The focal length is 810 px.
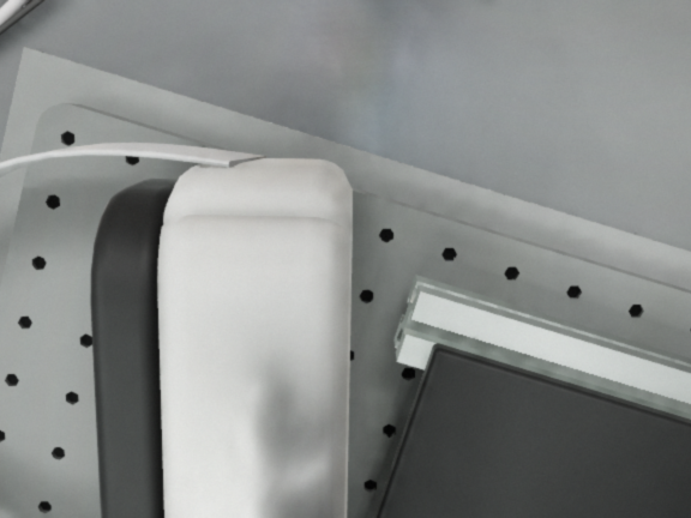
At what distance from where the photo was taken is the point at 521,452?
28.8 cm

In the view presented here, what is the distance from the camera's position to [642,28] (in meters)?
0.306

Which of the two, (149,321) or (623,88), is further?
(623,88)

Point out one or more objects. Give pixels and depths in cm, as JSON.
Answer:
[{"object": "headset", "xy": [242, 239], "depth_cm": 22.2}]

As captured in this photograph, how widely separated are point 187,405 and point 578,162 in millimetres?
181

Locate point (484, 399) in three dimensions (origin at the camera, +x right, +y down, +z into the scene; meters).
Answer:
(0.049, 0.050, 0.284)

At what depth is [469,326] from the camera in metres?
0.288

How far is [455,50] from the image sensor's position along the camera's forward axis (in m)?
0.309

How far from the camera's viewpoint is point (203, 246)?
0.728 ft

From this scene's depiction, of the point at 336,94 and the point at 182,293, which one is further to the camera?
the point at 336,94

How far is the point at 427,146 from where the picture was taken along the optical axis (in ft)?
1.037

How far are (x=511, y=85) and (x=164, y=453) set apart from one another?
186mm

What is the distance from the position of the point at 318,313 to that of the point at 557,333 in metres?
0.107

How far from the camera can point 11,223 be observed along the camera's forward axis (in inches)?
12.76

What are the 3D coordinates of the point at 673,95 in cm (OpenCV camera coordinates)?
(12.6, -6.3, 31.0)

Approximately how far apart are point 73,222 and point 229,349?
121 mm

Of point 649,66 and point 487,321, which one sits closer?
point 487,321

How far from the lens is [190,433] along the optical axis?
0.229 m
